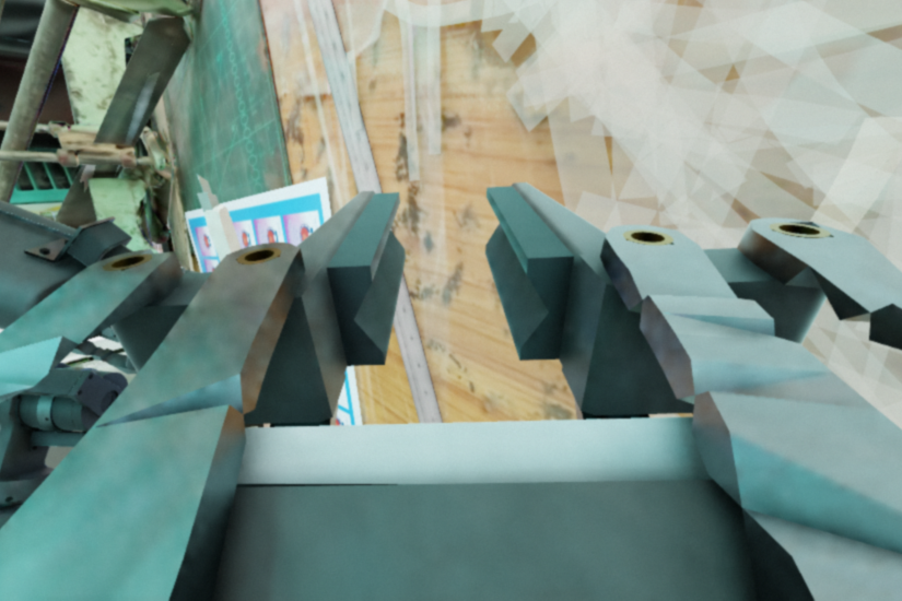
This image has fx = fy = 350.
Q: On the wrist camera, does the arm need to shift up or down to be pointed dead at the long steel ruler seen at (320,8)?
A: up
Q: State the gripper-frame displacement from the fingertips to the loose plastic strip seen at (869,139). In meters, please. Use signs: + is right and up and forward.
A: [+0.131, +0.024, +0.014]
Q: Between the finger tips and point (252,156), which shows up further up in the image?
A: point (252,156)
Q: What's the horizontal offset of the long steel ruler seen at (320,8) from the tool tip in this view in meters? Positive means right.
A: -0.100
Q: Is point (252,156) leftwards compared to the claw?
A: yes
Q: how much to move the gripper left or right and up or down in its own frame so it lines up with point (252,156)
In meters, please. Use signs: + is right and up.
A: [-0.230, -0.027]
